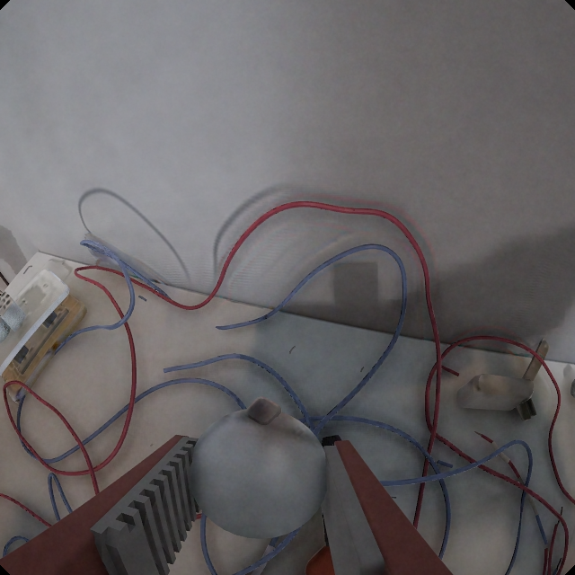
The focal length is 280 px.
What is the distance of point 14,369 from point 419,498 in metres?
0.330

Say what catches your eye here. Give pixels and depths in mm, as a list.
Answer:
- long blue wire (383,358): 154 mm
- pale elongated fitting (518,397): 136 mm

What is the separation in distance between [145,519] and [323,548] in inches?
5.11

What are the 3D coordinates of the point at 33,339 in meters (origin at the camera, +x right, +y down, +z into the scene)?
(-0.229, 0.047, 0.171)

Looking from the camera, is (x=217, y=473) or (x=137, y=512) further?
(x=217, y=473)

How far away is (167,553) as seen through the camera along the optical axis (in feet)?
0.100

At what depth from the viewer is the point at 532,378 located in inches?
5.87

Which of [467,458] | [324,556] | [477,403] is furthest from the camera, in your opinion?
[477,403]

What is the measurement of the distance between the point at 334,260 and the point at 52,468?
0.803 feet

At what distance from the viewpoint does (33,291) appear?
6.99 inches

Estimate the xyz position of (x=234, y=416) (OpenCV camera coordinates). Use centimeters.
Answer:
(-1.3, 3.1, 6.1)

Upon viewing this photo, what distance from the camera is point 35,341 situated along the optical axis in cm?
16.9

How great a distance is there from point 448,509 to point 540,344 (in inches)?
6.03

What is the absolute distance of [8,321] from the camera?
14.0cm

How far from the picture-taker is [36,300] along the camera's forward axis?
0.561ft

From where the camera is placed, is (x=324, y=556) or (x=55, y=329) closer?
(x=324, y=556)

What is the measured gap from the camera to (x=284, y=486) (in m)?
0.049

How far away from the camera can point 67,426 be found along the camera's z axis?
128mm
